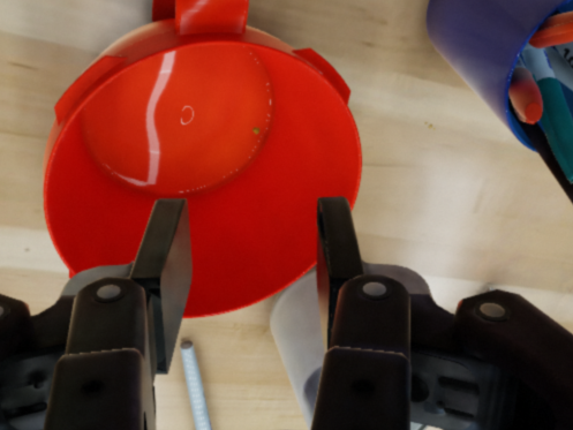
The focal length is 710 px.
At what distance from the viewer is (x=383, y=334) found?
0.111 meters

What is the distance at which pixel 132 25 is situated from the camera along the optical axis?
33.5 centimetres

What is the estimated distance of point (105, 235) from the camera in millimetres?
346

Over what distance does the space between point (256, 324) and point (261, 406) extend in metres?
0.077

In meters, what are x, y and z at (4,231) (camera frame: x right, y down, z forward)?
(-0.149, 0.008, 0.376)

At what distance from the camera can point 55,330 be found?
122 mm

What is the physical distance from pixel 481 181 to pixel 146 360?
1.242 ft

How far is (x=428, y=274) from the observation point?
1.608 ft

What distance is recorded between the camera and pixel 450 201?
1.506ft

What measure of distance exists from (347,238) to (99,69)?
15.7 centimetres

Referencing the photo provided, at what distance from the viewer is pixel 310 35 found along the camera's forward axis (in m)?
0.365

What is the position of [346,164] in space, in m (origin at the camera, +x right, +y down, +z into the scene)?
(0.028, -0.024, 0.331)

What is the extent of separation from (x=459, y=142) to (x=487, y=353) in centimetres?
33.7

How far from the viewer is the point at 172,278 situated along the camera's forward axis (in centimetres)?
14.3

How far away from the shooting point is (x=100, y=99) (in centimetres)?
34.6

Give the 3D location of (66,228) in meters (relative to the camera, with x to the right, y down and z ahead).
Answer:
(-0.097, 0.006, 0.316)
